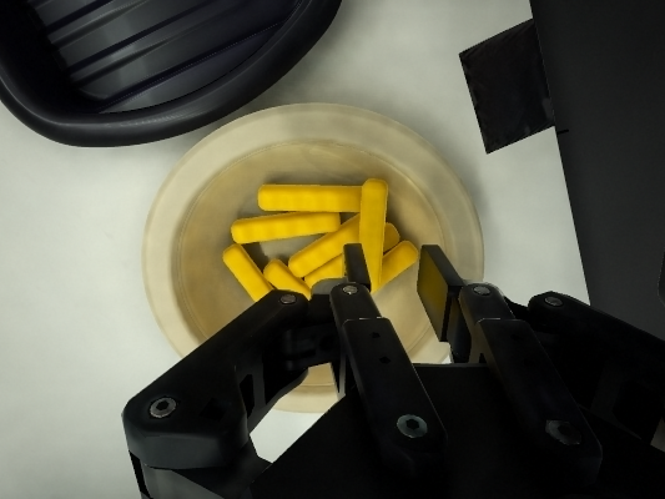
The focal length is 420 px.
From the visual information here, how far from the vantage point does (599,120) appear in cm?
98.1

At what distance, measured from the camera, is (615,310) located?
1179 millimetres

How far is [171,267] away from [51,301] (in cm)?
10.3

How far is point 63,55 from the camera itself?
0.188 meters

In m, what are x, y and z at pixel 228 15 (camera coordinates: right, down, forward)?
(-0.046, -0.103, 0.184)

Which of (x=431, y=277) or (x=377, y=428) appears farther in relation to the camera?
(x=431, y=277)

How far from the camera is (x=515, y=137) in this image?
0.212m

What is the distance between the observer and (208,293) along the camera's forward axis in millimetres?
221

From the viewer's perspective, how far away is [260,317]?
11.1 cm

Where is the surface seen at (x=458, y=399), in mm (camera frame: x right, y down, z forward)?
(26, 31, 89)

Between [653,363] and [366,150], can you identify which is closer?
[653,363]

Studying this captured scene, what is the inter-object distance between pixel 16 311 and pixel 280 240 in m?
0.163

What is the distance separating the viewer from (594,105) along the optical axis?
3.177ft

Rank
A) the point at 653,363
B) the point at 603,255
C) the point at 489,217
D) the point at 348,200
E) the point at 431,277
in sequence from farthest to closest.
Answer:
the point at 603,255
the point at 489,217
the point at 348,200
the point at 431,277
the point at 653,363

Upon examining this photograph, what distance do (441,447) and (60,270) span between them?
23.5 centimetres

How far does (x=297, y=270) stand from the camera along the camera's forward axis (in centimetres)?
22.2

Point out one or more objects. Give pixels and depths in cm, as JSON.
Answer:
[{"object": "yellow potato fry", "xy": [368, 237], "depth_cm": 19.9}]
